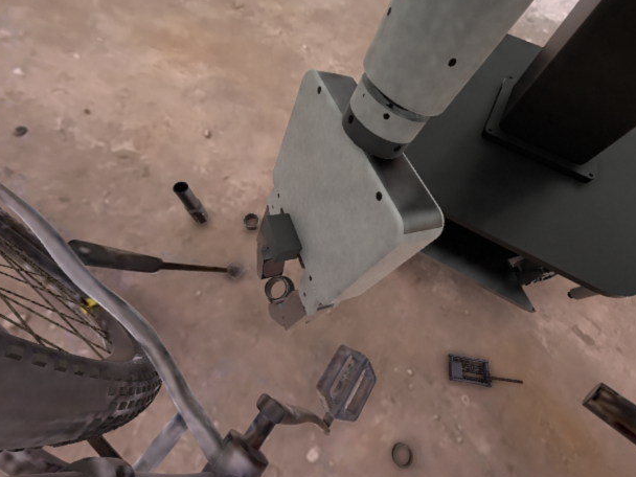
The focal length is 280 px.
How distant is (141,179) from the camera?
2.243 ft

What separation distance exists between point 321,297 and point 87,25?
126.6cm

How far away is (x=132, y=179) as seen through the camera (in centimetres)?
68.2

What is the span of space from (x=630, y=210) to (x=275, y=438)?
0.660 metres

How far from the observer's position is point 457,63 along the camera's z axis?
0.398 ft

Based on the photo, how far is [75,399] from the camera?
17.0 centimetres

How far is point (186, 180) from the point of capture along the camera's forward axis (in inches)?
26.96

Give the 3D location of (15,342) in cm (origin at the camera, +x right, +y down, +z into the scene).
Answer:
(-15.7, 5.4, 14.7)

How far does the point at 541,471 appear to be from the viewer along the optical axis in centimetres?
46.5

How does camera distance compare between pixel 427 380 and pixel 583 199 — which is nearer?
pixel 583 199

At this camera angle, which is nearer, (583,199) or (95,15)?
(583,199)

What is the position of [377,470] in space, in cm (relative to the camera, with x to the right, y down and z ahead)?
(9.8, 38.0, 45.1)

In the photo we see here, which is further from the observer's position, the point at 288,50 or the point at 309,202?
the point at 288,50

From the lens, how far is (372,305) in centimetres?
58.0

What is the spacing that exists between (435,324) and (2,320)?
83.4cm

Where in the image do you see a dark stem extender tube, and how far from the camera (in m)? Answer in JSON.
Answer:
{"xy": [200, 211], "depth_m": 0.604}

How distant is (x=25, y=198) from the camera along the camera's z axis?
630mm

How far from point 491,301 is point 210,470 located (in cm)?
59.6
